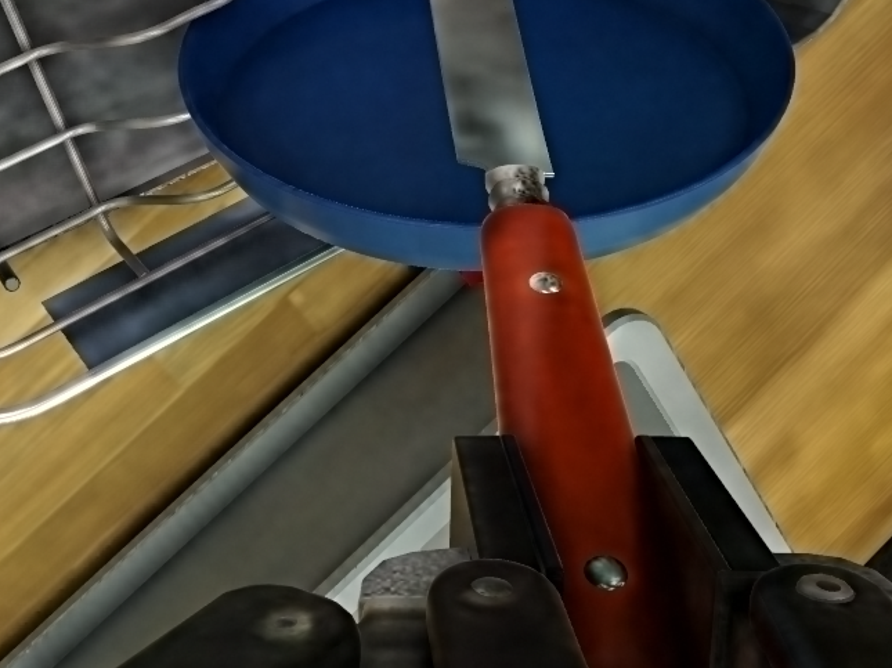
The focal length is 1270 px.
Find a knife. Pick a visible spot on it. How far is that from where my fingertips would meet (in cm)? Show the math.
Where the fingertips would meet: pixel (568, 508), depth ≈ 16.0 cm
Knife: pixel (596, 464), depth ≈ 15.0 cm
Ahead = object depth - fingertip depth = 15.0 - 16.0 = -1.0 cm
Right of the fingertips ≈ 0.1 cm
Down from the fingertips ≈ -0.7 cm
Straight-line distance = √(ahead² + right² + down²) = √((-1.0)² + 0.1² + (-0.7)²) = 1.2 cm
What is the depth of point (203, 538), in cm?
54.9
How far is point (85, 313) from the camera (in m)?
0.420
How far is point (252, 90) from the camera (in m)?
0.415
